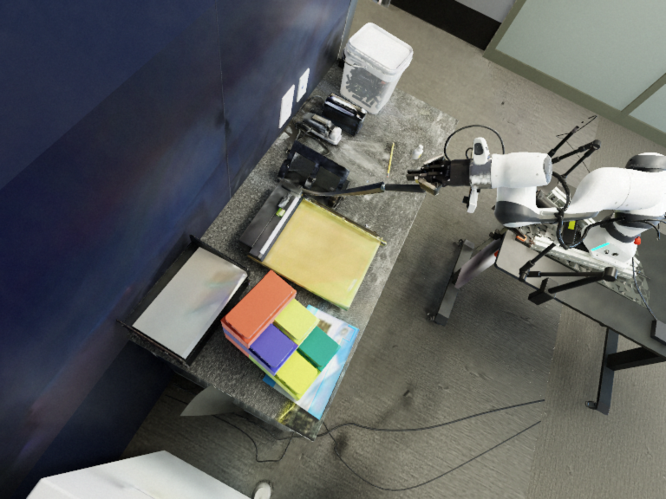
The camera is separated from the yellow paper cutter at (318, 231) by 1.4 meters.
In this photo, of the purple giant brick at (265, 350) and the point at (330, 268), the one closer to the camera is the purple giant brick at (265, 350).
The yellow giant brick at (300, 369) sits 1.1 meters from the camera.
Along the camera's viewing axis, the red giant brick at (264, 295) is 1.0 meters out.
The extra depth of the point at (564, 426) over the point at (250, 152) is 0.8 meters.
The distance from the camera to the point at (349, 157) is 1.6 meters.
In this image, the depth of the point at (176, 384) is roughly 1.9 meters.
